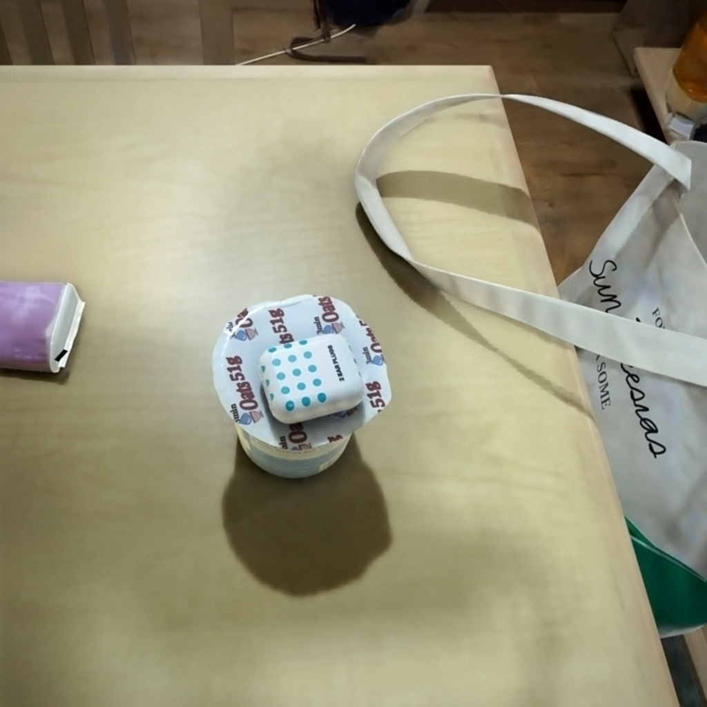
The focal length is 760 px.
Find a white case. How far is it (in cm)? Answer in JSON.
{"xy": [310, 392], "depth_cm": 39.4}
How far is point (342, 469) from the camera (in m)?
0.49
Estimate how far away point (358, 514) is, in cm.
47.3
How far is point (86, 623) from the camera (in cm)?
42.6
